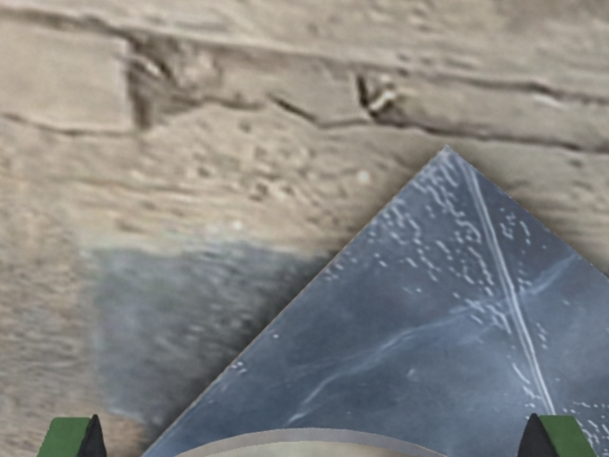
Q: I'd like the distance from the camera to pixel (452, 454).
A: 9.6 inches
Q: Compute the depth of pixel (527, 414) in camera coordinates.
A: 9.3 inches
Q: distance camera pixel (473, 337)
A: 8.4 inches
Q: Judging from the image, how far is pixel (541, 284) from pixel (452, 454)?
A: 3.3 inches
Q: Depth to pixel (469, 359), please.
A: 8.6 inches
Q: How far is it from pixel (347, 334) over to pixel (325, 292)?
A: 0.8 inches
